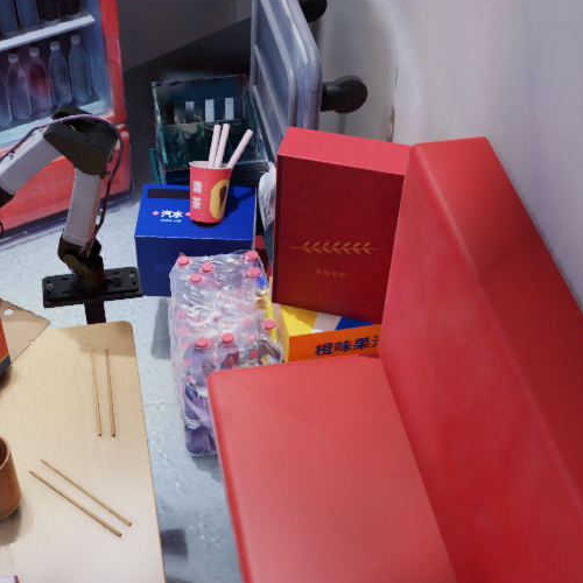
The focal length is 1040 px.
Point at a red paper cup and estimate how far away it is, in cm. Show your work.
Position in the image: (209, 176)
Edges: (195, 220), (229, 125)
Span in the image = sqrt((229 - 195)**2 + (220 - 125)**2) = 101 px
Actual span ~ 26.8 cm
Distance = focal length * actual span / span in the image = 1040 * 26.8 / 101 = 276.0 cm
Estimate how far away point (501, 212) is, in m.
1.870
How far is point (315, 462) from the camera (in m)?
2.259
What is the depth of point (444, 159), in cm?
198.1
